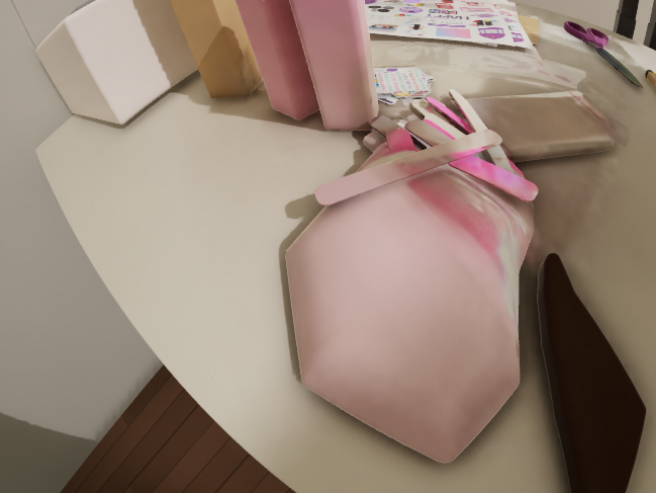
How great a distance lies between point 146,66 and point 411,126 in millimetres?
307

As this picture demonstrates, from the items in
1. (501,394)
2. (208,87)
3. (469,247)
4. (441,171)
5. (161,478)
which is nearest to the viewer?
(501,394)

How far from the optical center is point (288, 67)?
18.8 cm

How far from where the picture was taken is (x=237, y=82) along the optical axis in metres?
0.261

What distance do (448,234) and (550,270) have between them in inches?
1.92

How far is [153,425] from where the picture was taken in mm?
764

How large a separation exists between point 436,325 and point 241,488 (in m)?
0.843

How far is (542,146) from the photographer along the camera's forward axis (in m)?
0.164

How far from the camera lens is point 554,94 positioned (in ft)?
0.651

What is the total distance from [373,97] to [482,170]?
0.297 feet

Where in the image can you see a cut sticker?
(418, 84)

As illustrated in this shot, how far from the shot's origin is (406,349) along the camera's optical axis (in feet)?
0.328

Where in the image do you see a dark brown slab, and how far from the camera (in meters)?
(579, 403), 0.080 meters

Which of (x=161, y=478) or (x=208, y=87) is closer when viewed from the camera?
(x=208, y=87)

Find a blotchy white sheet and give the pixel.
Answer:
(469, 56)

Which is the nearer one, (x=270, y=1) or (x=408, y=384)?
(x=408, y=384)

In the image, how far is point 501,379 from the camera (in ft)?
0.305

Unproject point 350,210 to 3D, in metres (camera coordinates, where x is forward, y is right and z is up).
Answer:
(0.139, 0.010, 0.016)

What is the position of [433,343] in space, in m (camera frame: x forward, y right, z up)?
(0.099, 0.035, -0.032)

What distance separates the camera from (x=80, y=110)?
35.9 centimetres
